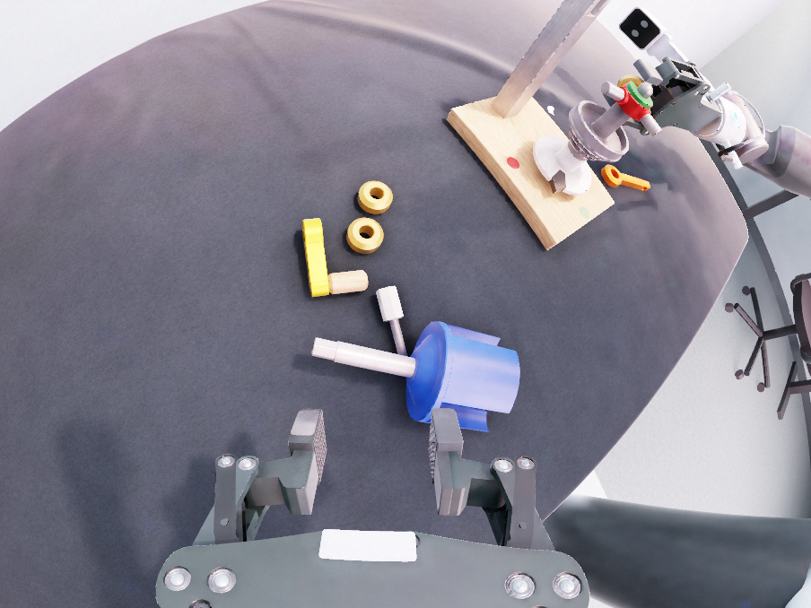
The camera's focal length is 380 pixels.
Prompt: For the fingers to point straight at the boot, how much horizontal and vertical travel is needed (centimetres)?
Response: right 17, then up 15

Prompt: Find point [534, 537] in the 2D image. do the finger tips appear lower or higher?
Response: higher

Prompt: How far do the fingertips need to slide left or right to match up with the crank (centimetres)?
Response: left 3

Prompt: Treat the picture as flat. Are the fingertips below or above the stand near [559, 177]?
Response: below

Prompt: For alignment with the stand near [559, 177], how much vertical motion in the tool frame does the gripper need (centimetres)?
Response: up 9

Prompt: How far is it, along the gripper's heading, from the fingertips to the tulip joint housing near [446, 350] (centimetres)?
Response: 8

